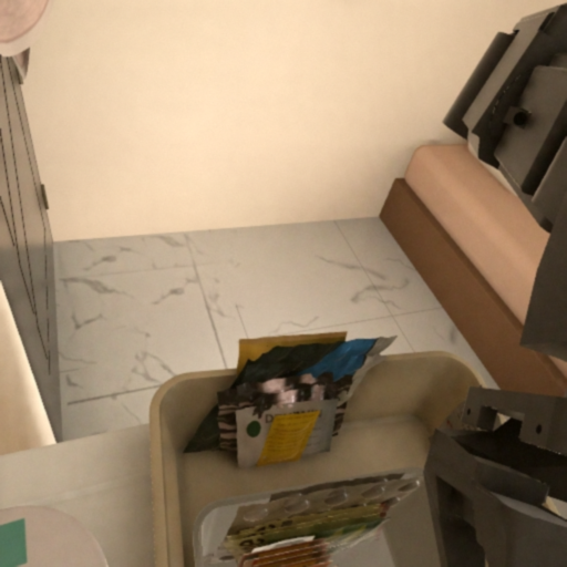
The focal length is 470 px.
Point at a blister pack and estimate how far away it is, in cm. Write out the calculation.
Position in the image: (285, 493)
Opposite edges: (271, 496), (405, 473)
Size in the image = √((405 - 271)² + (496 - 473)²) = 136 px
Real size ≈ 7.5 cm
Distance from the camera = focal length × real size / size in the image = 470 × 7.5 / 136 = 25.9 cm
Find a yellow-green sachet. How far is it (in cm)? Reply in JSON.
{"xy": [298, 521], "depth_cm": 26.5}
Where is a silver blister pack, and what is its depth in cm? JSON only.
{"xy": [399, 487], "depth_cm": 26.5}
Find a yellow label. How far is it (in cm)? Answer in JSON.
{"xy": [285, 446], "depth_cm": 34.2}
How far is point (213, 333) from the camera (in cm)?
168.7
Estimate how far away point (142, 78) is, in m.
1.497
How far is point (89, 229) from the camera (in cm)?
185.5
